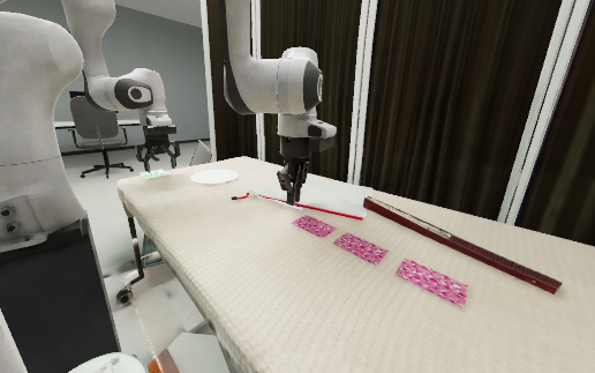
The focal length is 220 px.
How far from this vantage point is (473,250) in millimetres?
443

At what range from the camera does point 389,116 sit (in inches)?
33.71

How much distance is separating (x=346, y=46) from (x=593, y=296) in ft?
2.951

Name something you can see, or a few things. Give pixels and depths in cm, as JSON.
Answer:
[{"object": "folding fan", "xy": [466, 246], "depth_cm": 45.1}, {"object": "pink patterned card", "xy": [311, 228], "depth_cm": 49.1}]

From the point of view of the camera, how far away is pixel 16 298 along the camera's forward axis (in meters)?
0.360

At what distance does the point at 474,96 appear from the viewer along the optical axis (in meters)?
0.705

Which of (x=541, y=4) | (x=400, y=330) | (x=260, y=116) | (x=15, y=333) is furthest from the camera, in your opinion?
(x=260, y=116)

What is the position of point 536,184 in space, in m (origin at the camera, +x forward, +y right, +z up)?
(0.674, 0.639, 0.017)

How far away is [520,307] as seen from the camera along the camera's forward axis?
346 millimetres

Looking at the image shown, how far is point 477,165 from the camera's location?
753mm

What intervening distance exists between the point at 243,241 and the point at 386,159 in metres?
0.696

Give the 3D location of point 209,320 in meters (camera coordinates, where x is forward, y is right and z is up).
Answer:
(0.309, -0.130, -0.185)

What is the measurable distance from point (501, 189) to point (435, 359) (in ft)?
2.247

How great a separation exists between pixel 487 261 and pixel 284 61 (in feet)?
1.596

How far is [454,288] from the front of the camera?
36.4 centimetres

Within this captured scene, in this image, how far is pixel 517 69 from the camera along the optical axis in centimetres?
64.1

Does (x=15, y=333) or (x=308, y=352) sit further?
(x=15, y=333)

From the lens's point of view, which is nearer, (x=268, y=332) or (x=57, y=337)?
(x=268, y=332)
